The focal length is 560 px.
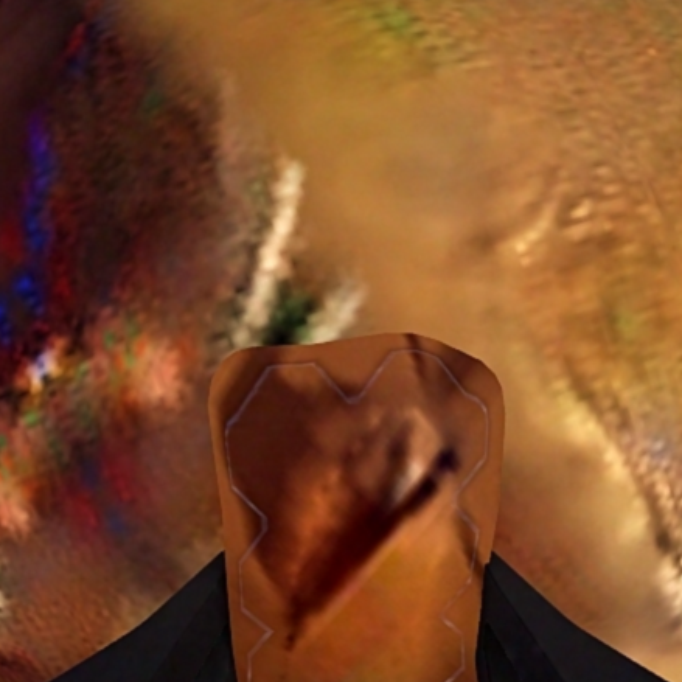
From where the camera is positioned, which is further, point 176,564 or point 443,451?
point 176,564

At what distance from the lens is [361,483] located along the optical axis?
0.09 metres

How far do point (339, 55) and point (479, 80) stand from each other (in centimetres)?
3.1

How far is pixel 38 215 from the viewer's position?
12.3 centimetres

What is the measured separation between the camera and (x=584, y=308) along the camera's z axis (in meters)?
0.12

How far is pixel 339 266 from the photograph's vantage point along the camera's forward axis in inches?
4.74

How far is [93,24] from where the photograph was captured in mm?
119

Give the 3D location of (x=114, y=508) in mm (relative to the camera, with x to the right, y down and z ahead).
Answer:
(-52, 37, 116)

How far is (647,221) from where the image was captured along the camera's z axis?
0.11 m

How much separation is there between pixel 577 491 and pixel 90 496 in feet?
0.36

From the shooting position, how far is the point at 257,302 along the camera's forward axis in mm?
118

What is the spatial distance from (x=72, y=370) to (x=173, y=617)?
74mm

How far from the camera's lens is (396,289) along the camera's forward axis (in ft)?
0.40

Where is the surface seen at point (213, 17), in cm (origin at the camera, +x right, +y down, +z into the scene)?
(-3.2, -8.0, 12.0)

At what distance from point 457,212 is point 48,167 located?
99mm

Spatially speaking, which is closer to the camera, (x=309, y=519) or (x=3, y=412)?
(x=309, y=519)

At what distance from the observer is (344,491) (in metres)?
0.09

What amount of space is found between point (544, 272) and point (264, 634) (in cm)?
9.6

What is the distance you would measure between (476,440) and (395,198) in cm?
5.8

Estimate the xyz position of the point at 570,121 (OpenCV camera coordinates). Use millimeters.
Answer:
(52, -51, 114)
